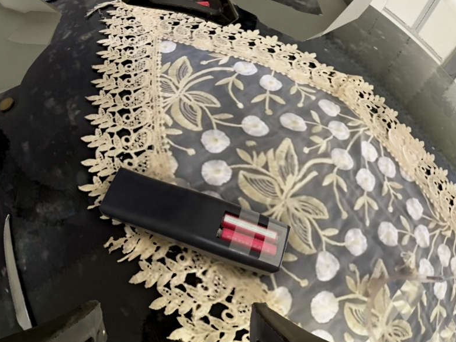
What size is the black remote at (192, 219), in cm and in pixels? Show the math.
Physical size ≈ 14.6 cm
Edge pixels: (108, 188), (284, 253)
Size in pixels = √((284 − 108)² + (253 − 188)²) = 188 px
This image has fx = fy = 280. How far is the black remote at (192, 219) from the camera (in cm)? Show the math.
Depth = focal length × physical size ÷ size in pixels = 280 × 14.6 ÷ 188 = 21.7 cm
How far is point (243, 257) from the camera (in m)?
0.198
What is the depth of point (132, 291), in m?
0.209
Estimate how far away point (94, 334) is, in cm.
8.1
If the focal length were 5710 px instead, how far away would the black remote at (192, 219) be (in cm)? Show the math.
Depth = focal length × physical size ÷ size in pixels = 5710 × 14.6 ÷ 188 = 443.4 cm
